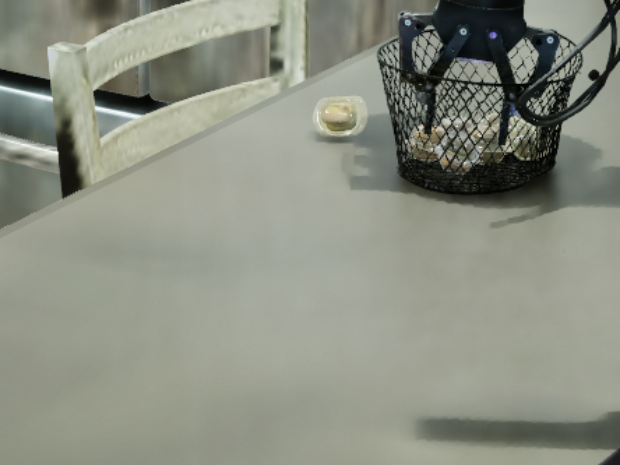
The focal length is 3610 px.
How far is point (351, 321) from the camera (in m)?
2.814
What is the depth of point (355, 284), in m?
2.900
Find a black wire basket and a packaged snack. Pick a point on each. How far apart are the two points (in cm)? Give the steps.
Black wire basket: pixel (549, 164), depth ≈ 318.7 cm
Packaged snack: pixel (330, 115), depth ≈ 326.4 cm
Gap in the image plane ≈ 19.5 cm
Depth gap = 326.4 − 318.7 = 7.7 cm
Distance = √(gap in the image plane² + depth gap²) = √(19.5² + 7.7²) = 21.0 cm
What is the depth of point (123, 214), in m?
3.068
